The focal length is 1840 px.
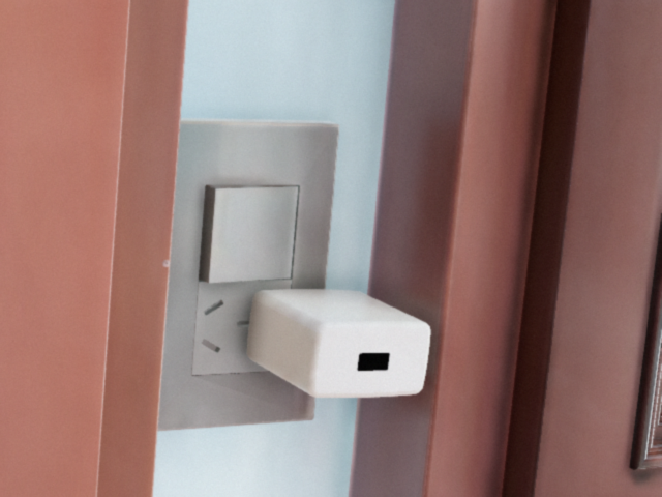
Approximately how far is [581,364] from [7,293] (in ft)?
0.754

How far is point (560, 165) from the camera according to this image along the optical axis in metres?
0.681

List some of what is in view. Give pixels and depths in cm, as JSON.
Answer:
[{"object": "light switch rocker", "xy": [229, 253], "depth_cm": 68.7}, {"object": "white charger plug", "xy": [298, 326], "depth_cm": 66.8}]

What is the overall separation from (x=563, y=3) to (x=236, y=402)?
195 millimetres

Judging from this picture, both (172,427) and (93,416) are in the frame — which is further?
(172,427)

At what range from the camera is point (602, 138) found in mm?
680

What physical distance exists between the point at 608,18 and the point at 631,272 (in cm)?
9.9

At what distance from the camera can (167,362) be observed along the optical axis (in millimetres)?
688

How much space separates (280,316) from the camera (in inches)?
26.76

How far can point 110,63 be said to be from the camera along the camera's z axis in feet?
1.921

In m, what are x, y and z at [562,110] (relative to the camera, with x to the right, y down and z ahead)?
(0.085, -0.051, 0.679)

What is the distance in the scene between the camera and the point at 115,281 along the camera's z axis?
611mm

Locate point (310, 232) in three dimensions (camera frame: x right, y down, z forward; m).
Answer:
(-0.008, -0.006, 0.706)

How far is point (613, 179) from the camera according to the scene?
687 millimetres

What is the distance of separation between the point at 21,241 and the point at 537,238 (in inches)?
8.18

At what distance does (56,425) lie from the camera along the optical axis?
1.981 feet

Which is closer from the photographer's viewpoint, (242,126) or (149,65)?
(149,65)

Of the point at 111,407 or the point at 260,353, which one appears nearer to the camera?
the point at 111,407
